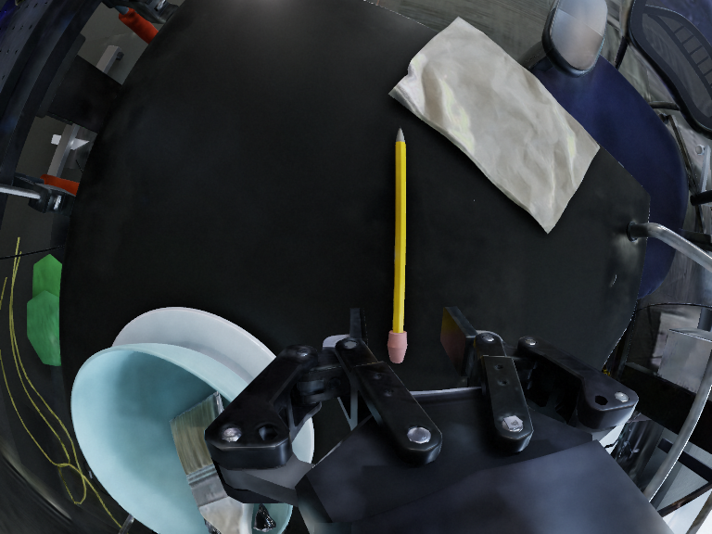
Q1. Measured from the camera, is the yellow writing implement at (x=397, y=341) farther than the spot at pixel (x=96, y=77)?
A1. no

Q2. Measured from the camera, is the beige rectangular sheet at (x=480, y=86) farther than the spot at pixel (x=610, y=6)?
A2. no

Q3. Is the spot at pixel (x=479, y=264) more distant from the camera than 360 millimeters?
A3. no

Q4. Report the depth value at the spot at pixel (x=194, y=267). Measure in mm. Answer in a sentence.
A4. The camera sees the spot at pixel (x=194, y=267) at a depth of 215 millimeters.

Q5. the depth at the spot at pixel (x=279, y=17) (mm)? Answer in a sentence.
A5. The scene depth at the spot at pixel (x=279, y=17) is 204 millimeters.

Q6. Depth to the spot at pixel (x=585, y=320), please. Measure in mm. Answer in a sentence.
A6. The distance from the camera to the spot at pixel (x=585, y=320) is 223 millimeters.

